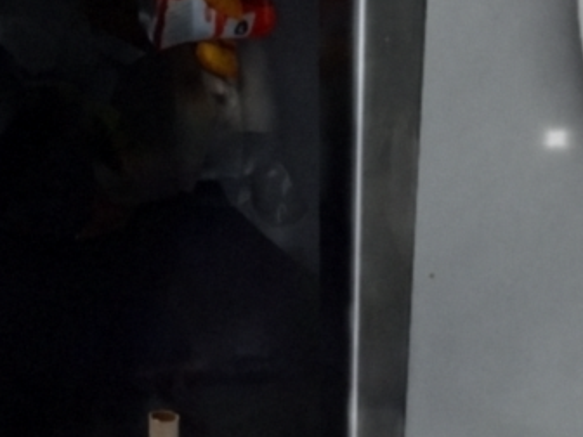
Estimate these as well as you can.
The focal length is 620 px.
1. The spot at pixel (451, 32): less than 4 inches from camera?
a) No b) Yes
a)
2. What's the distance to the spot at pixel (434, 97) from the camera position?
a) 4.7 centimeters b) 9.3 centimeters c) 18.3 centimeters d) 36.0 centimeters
c)
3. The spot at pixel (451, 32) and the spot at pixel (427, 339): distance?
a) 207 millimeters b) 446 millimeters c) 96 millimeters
c)
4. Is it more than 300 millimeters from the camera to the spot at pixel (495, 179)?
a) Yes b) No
b)
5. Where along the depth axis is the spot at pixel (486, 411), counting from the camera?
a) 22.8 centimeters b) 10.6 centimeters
a)
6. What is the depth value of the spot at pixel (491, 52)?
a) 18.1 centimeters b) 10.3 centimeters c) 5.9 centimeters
a)
